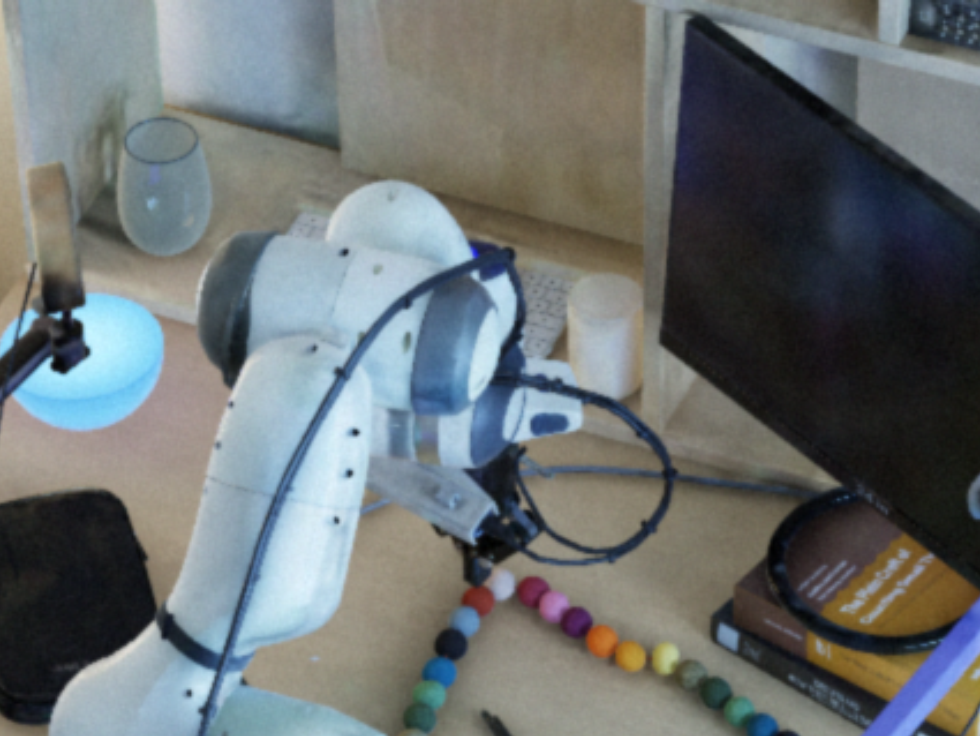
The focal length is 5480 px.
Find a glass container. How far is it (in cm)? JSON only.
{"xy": [153, 215], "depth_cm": 483.0}
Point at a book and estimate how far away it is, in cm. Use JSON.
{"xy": [835, 695], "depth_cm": 445.4}
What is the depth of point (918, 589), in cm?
446.6
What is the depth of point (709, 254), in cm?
445.9
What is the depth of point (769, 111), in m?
4.314
